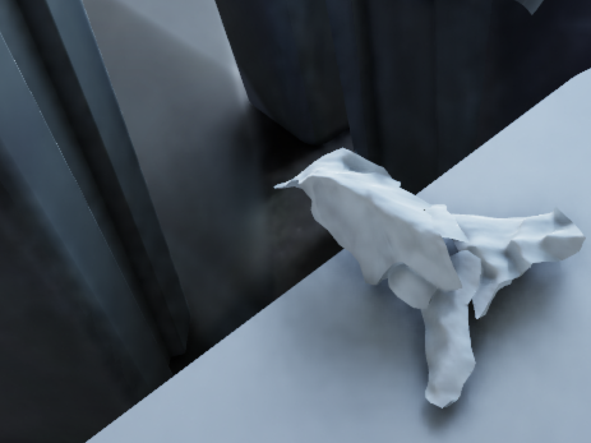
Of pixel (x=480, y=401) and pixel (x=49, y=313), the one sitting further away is pixel (x=49, y=313).
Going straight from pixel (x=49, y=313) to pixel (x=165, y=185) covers 0.548 meters.
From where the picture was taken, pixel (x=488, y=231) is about 0.246 meters away.
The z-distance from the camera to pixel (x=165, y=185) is 1.163 meters.
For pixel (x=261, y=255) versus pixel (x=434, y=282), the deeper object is pixel (x=261, y=255).
